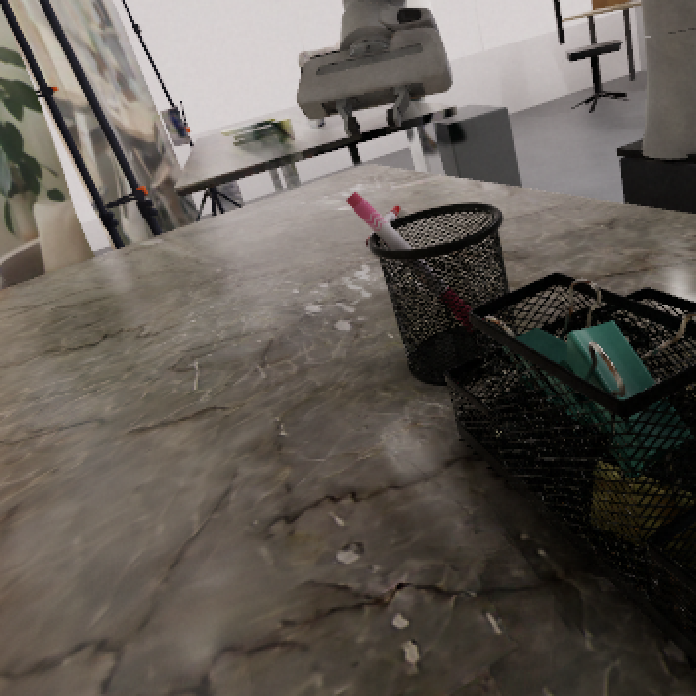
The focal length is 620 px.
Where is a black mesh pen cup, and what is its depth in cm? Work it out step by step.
Pixel: (422, 372)
Edge pixels: (393, 311), (506, 273)
Apparent size = sqrt((506 - 393)^2 + (311 - 273)^2) = 119 px
Physical size ≈ 7.7 cm
Depth = focal length * physical size / apparent size = 620 * 7.7 / 119 = 40.1 cm
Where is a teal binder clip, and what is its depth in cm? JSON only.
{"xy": [546, 345], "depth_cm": 27.5}
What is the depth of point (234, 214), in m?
1.11
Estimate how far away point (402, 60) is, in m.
0.77
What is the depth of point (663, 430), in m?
0.20
